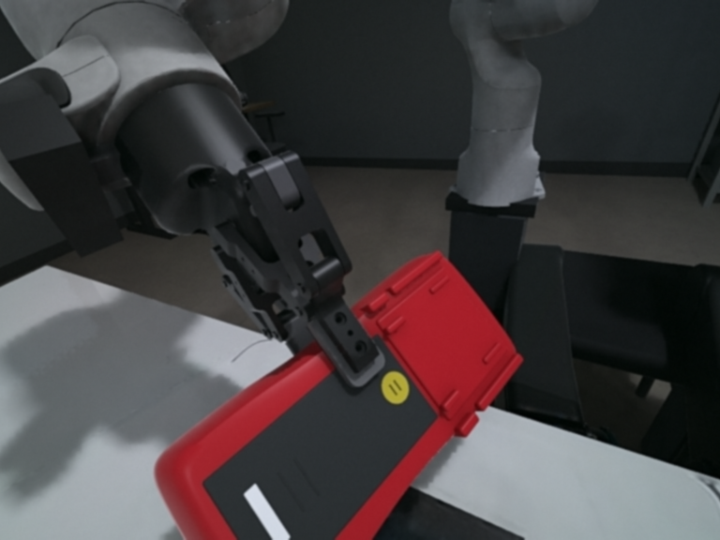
Input: Between the spot at pixel (348,335) and the spot at pixel (530,531), what's closest to the camera?
Output: the spot at pixel (348,335)
Input: Distance of the spot at pixel (518,148) from the lens?
Output: 668 mm
Input: Find the distance between the spot at pixel (370,367) and the camera.
Output: 164 mm
Input: Say the depth of the spot at pixel (475,526).
Output: 201 mm
Input: I'm trying to tell which is farther from the camera, the spot at pixel (67,510) or the spot at pixel (172,501).
Output: the spot at pixel (67,510)
Input: Report the point-to-point distance between the spot at pixel (172,501) and the spot at pixel (67,510).
Output: 170 mm
